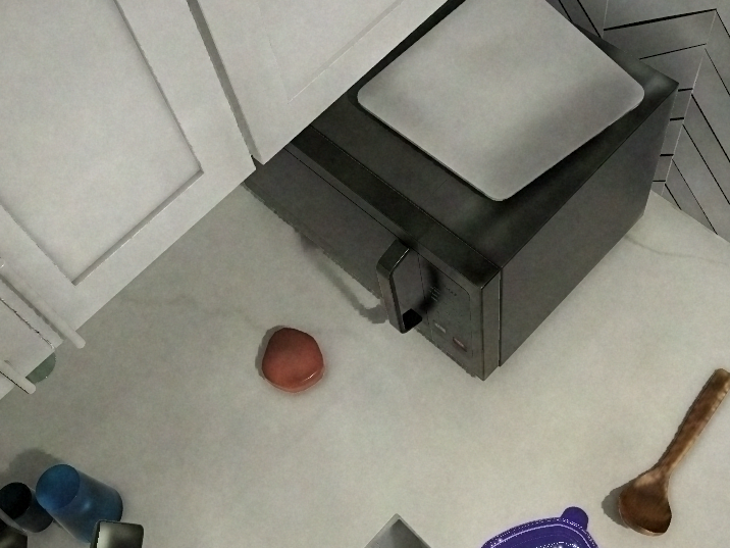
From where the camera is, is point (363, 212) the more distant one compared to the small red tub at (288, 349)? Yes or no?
no
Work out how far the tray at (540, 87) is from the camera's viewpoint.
1.08 m or so.
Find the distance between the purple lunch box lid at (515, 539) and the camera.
Close to 1.18 m.
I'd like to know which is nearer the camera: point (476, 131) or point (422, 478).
Point (476, 131).
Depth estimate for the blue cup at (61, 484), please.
About 1.16 m from the camera.
